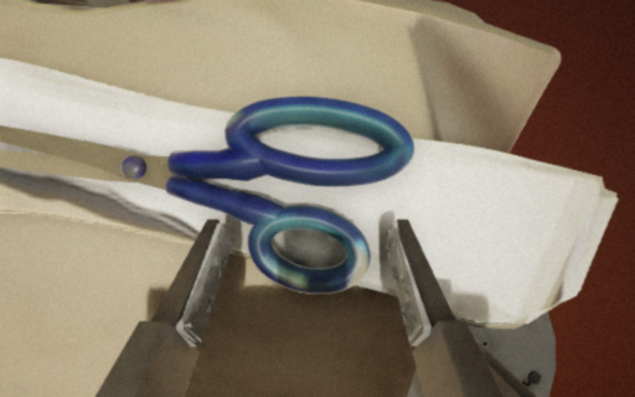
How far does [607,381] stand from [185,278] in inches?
61.19

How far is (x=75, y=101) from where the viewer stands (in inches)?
4.53

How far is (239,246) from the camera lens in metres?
0.115

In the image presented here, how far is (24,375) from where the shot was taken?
0.121 metres

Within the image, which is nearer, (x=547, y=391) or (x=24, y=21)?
(x=24, y=21)

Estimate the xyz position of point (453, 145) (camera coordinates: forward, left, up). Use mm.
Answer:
(115, -65, 25)

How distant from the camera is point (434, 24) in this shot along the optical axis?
12.2 centimetres

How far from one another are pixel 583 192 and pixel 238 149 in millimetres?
160

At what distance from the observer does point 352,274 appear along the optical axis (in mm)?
100

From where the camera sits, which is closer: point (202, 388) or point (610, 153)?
point (202, 388)

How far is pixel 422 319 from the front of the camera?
0.221 feet

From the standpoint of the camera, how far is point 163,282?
0.121m

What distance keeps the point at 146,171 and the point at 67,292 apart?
3.11 inches

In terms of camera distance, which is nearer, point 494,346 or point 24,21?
point 24,21

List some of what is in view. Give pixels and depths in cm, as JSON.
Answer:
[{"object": "blue handled scissors", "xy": [278, 112], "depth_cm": 10.1}]

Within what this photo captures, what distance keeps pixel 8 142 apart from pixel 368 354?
19.0 cm

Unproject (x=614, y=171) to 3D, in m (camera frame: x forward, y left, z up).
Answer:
(0.920, -1.125, 0.101)

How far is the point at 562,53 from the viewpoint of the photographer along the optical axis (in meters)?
0.924
